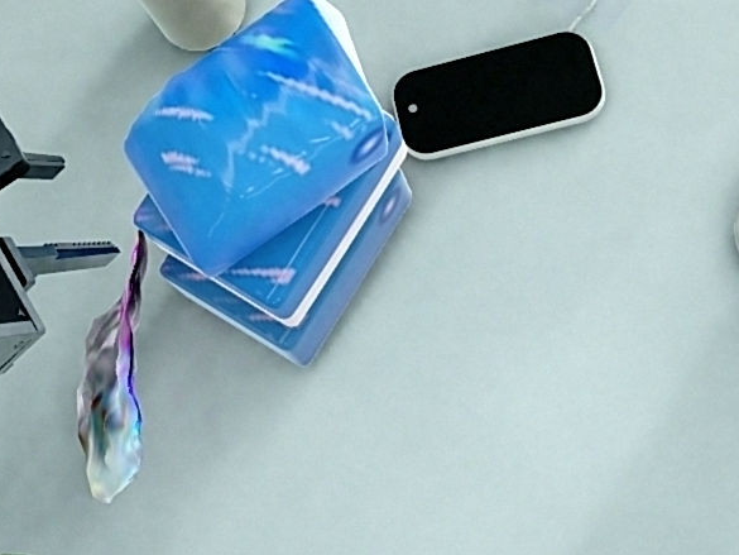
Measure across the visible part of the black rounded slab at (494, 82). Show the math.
True span ≈ 6.0 cm
Opposite edges: (487, 52), (509, 140)
Span in pixels = √((509 - 487)² + (140 - 52)²) = 91 px
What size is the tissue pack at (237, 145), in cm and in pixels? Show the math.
True span ≈ 13.5 cm
Opposite edges: (155, 203), (359, 62)
Span in pixels = √((359 - 155)² + (203 - 62)²) = 248 px
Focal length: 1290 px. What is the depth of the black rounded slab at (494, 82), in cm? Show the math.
Distance from the camera = focal length · true span / span in pixels = 1290 · 6.0 / 91 = 85.1 cm
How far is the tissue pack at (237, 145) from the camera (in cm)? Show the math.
Distance from the camera = focal length · true span / span in pixels = 1290 · 13.5 / 248 = 70.2 cm
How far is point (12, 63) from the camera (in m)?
0.939
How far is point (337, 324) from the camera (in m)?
0.799
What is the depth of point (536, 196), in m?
0.791
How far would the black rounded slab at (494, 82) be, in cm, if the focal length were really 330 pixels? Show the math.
Distance from the camera = focal length · true span / span in pixels = 330 · 6.0 / 91 = 21.8 cm
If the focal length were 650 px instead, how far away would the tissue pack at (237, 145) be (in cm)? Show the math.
Distance from the camera = focal length · true span / span in pixels = 650 · 13.5 / 248 = 35.4 cm
